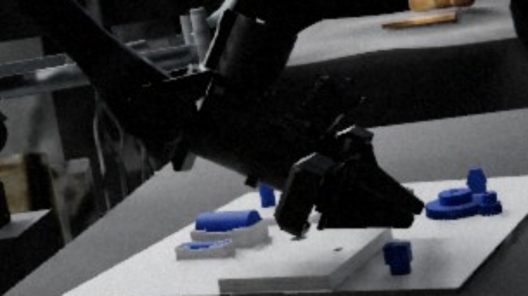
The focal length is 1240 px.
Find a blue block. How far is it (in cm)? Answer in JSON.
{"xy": [397, 267], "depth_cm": 103.2}
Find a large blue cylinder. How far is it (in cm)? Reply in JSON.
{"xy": [232, 218], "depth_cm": 120.3}
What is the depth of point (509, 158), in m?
1.480
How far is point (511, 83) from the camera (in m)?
2.538
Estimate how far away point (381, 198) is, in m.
1.026
